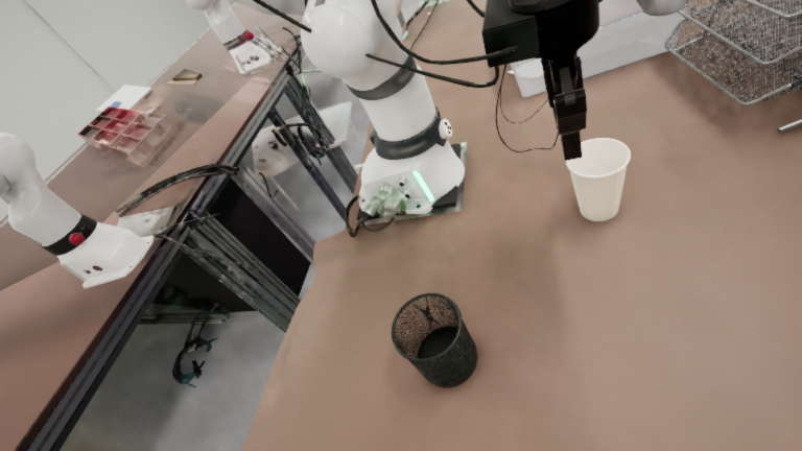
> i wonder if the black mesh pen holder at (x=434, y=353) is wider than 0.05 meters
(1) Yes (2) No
1
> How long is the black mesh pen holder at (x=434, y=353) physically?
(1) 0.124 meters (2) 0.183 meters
1
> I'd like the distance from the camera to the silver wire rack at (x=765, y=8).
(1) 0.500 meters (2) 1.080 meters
1
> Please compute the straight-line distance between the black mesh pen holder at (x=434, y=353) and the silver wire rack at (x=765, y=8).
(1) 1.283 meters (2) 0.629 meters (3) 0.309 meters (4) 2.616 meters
2
